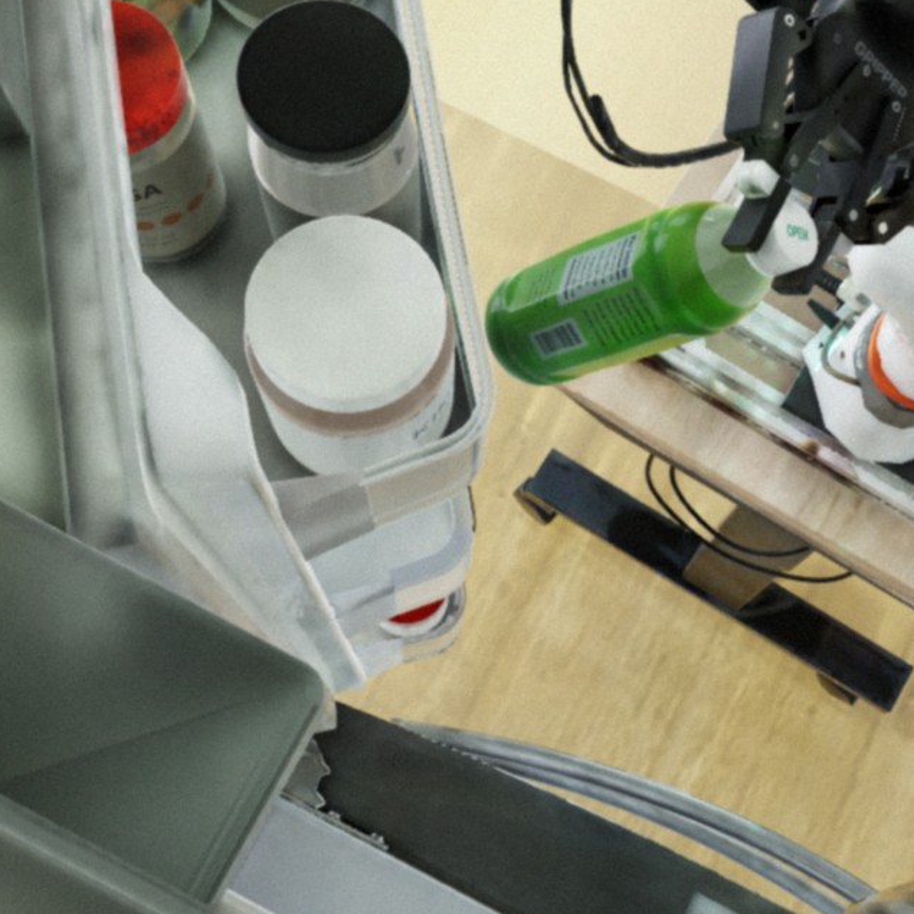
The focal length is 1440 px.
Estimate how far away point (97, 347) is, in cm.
42.9
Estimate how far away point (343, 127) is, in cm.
52.3
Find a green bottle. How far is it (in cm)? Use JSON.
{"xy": [645, 277], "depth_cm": 68.2}
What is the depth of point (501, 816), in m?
1.229
